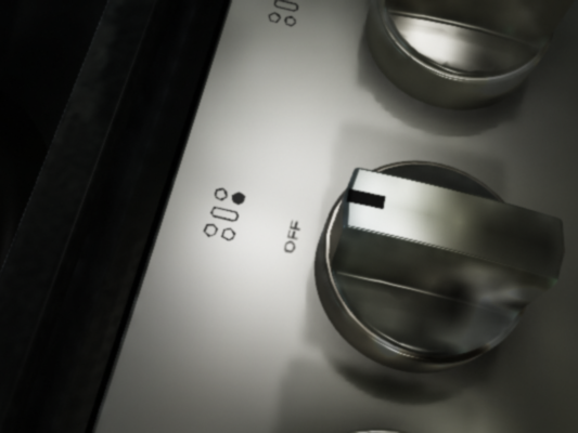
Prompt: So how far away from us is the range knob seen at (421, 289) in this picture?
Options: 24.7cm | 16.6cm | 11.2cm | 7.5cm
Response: 16.6cm

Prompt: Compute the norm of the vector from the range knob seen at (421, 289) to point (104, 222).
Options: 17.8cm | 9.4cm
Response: 9.4cm

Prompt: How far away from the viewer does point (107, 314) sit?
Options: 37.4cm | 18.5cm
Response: 18.5cm

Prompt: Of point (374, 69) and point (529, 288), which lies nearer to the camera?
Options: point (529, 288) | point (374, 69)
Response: point (529, 288)

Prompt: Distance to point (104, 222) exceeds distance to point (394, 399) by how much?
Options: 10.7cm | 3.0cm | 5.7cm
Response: 3.0cm

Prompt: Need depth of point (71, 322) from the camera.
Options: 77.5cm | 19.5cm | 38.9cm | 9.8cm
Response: 19.5cm

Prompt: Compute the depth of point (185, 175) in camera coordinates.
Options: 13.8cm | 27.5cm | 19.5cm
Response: 19.5cm

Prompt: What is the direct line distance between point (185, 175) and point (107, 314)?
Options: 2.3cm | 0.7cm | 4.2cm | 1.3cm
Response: 4.2cm

